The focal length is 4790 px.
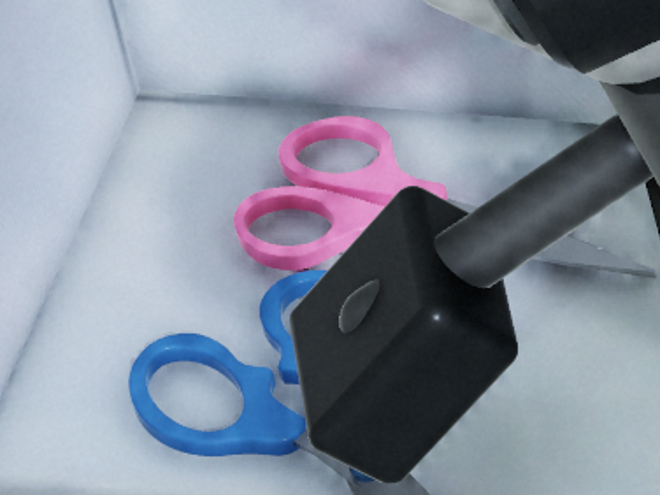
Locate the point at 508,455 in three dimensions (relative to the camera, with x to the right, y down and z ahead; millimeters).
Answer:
(47, 55, 1267)

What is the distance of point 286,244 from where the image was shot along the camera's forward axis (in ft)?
4.40

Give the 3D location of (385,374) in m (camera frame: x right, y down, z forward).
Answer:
(0.010, 0.024, 0.909)

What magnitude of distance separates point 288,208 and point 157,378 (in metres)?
0.07

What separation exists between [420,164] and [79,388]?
0.12 metres

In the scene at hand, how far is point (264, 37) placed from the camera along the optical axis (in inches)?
53.86

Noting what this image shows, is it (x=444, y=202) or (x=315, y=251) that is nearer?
(x=444, y=202)

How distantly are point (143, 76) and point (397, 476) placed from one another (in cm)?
48.3

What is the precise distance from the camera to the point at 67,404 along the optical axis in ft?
4.29

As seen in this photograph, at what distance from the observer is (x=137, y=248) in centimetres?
134.9

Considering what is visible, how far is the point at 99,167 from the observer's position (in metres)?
1.37

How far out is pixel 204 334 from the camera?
1319 mm

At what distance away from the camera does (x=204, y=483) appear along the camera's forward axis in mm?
1278

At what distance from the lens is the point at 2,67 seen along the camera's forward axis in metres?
1.30

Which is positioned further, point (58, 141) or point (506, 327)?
point (58, 141)

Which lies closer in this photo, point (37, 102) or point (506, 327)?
point (506, 327)

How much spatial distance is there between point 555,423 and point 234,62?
17.0 centimetres
